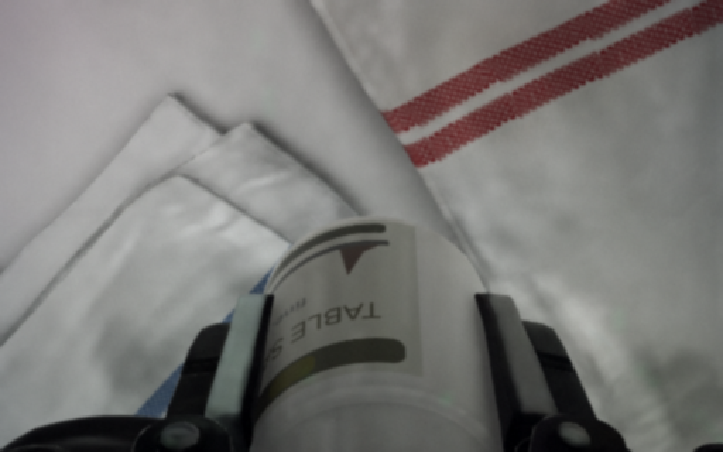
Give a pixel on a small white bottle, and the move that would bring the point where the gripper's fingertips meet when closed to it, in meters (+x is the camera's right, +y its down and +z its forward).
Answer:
(359, 298), offset (-0.003, -0.010, -0.025)

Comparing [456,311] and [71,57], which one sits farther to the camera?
[71,57]

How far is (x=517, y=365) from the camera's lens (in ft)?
0.39

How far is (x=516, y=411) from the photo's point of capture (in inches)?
4.32

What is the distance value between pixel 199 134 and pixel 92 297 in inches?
3.22

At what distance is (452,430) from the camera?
0.345 ft

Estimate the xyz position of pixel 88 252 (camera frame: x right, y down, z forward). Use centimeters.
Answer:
(-10.6, 1.0, 31.2)

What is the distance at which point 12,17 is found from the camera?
0.936ft

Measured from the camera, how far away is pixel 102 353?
333 millimetres

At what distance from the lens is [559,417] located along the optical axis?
4.19 inches

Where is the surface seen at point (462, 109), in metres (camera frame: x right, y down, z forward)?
(0.036, -0.042, 0.287)

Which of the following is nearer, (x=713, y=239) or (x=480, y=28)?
(x=480, y=28)

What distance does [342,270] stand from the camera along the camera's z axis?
13.4cm

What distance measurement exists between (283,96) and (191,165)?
43 millimetres

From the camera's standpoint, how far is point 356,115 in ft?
0.99

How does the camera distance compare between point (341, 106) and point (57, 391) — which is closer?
point (341, 106)

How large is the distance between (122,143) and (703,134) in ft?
0.71

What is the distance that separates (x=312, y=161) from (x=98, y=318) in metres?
0.11
